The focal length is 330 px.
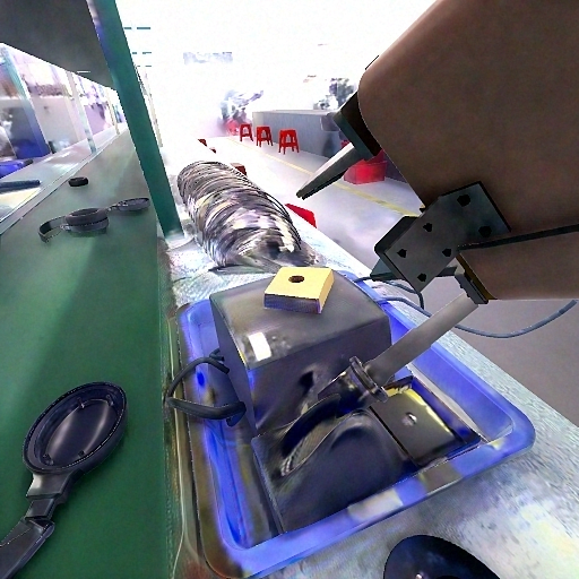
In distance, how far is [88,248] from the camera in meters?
0.814

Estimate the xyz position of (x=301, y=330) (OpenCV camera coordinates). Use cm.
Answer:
(1.1, 3.7, 29.7)

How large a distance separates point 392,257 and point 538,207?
5.6cm

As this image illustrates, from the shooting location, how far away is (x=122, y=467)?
0.311 meters

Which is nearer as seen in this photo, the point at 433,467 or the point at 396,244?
the point at 396,244

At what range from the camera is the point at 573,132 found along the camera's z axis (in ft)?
0.334

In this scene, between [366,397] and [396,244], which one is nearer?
[396,244]

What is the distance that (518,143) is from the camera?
11.3 cm

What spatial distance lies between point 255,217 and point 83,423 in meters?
0.513

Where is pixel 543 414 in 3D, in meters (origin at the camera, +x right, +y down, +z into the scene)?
(0.258, 0.127, 0.335)

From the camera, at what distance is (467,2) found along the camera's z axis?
3.82 inches

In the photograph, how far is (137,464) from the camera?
31.3 centimetres

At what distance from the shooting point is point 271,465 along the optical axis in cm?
26.6

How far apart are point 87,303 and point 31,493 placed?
0.371 m

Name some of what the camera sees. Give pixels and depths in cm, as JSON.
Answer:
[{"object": "grey soldering iron", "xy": [383, 362], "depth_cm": 27.0}, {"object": "blue plastic tray", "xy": [249, 526], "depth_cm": 25.8}, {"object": "black soldering iron stand", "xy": [299, 473], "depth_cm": 24.1}, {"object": "yellow sponge", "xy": [299, 291], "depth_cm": 31.9}, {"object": "black headphones", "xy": [75, 443], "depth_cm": 33.0}, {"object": "black power cord", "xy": [180, 405], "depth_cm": 31.7}]

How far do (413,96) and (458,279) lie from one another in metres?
0.107

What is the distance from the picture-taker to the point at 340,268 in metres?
0.642

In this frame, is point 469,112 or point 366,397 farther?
point 366,397
